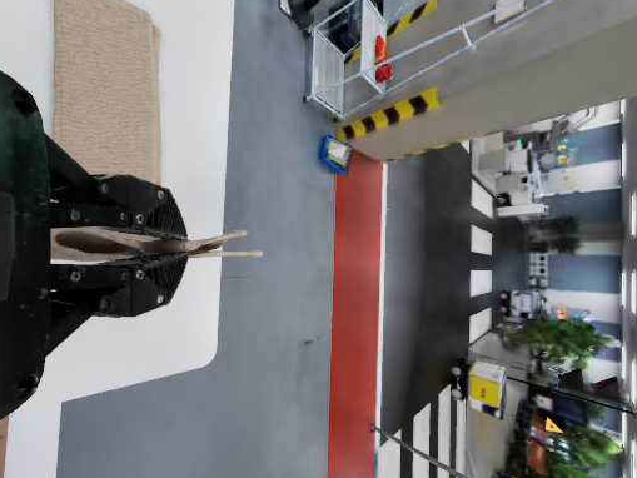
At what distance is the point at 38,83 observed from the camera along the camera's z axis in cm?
37.1

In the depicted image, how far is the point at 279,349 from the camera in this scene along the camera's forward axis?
173.9 centimetres

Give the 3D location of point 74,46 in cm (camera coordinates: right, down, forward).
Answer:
(-43.8, -33.3, 40.5)

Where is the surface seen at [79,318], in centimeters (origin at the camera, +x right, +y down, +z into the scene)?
(-9.4, 3.1, 8.3)

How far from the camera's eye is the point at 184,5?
0.570m

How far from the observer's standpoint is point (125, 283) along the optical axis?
0.104 metres

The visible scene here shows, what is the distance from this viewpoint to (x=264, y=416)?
1.611 metres

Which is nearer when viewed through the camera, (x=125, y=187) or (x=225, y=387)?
(x=125, y=187)

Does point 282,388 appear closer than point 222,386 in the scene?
No

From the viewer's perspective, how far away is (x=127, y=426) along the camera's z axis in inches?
39.71

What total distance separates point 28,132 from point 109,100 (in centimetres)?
56.2

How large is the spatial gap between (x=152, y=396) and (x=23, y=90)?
1.530 m

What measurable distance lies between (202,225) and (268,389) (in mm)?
1510

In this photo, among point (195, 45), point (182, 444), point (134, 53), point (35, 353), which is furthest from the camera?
point (182, 444)

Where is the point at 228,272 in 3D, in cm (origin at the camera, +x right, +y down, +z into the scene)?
(-58.7, 21.0, 145.8)

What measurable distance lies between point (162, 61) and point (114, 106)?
157 mm

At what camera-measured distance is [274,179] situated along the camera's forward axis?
5.829 feet

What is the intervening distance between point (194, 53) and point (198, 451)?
5.836 feet

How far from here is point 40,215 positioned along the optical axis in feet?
0.182

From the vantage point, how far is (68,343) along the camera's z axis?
0.377 metres

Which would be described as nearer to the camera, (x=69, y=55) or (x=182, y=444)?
(x=69, y=55)

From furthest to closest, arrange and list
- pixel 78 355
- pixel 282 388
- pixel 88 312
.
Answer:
pixel 282 388
pixel 78 355
pixel 88 312

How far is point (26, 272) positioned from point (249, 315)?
1.641 meters
